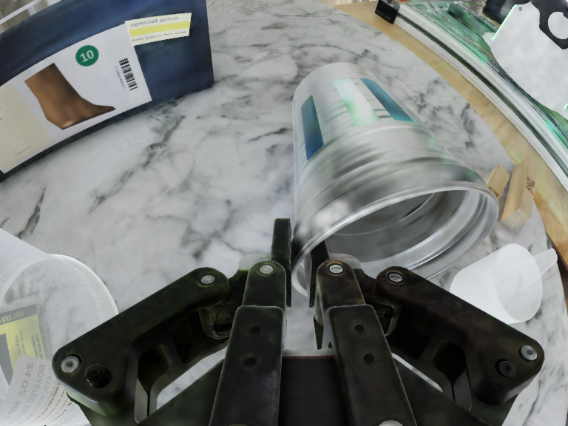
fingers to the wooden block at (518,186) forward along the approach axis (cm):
6.9
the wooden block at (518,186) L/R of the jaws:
right
